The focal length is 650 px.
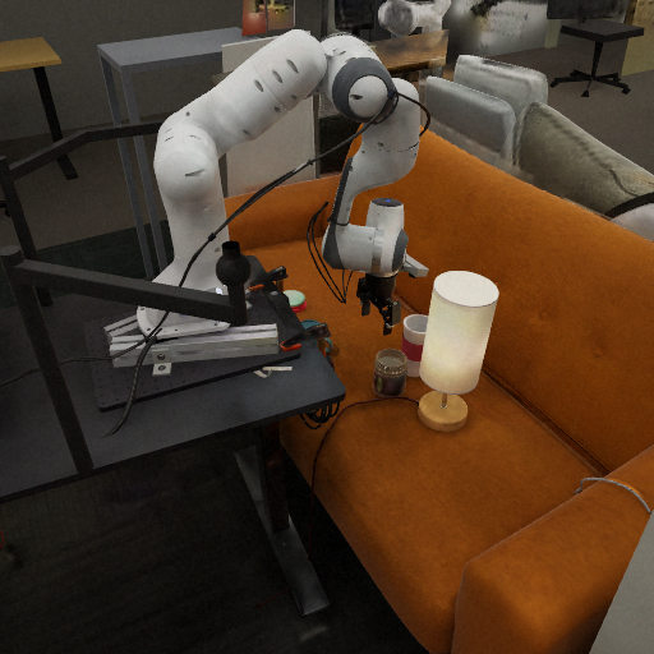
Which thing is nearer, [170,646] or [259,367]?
[259,367]

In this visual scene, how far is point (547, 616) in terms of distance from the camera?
1.049 m

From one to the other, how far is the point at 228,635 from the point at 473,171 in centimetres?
142.9

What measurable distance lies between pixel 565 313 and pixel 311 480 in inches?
29.49

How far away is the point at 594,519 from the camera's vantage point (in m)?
1.184

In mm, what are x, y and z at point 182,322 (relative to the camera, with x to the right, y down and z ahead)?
(-289, -9, 1289)

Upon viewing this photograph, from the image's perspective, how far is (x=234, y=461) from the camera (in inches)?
83.00

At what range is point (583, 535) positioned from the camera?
1.155 m

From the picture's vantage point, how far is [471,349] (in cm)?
142.1

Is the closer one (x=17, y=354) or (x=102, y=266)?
(x=17, y=354)

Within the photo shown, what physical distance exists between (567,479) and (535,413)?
0.746 feet

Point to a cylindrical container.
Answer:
[390,363]

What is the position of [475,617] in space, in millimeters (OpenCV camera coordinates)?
(265, 518, 1151)

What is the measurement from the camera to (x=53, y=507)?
6.475 feet

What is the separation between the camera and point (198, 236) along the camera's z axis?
120.3cm

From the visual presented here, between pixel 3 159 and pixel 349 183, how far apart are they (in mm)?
703

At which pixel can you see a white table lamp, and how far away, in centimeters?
[452, 294], 149.7 centimeters

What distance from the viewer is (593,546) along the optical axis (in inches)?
44.75

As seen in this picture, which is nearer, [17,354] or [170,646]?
[17,354]
